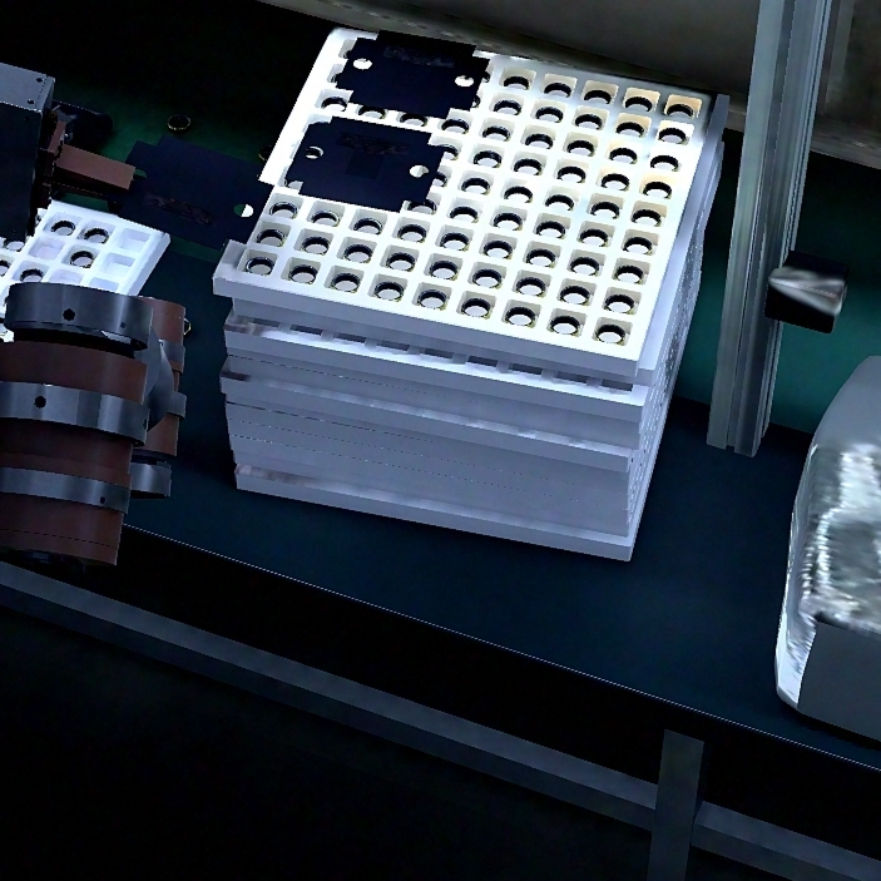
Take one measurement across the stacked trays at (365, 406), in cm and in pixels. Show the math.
True size ≈ 33.9 cm
Opposite edges: (219, 373), (628, 466)
Size in pixels = sqrt((628 - 219)^2 + (466 - 373)^2) = 419 px
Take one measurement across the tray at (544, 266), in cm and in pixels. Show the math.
True size ≈ 34.0 cm
Opposite edges: (270, 154), (677, 234)
Size in pixels = sqrt((677 - 270)^2 + (234 - 154)^2) = 415 px
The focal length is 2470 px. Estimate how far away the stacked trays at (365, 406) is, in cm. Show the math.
Depth = focal length * true size / size in pixels = 2470 * 33.9 / 419 = 199.8 cm
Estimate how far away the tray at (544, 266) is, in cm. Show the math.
Depth = focal length * true size / size in pixels = 2470 * 34.0 / 415 = 202.4 cm
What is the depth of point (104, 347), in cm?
141.1
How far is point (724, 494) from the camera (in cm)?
207.1
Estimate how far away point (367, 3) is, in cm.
251.6
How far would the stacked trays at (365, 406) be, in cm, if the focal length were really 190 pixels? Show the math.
Depth = focal length * true size / size in pixels = 190 * 33.9 / 419 = 15.4 cm
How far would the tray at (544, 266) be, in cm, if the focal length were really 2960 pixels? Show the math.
Depth = focal length * true size / size in pixels = 2960 * 34.0 / 415 = 242.5 cm
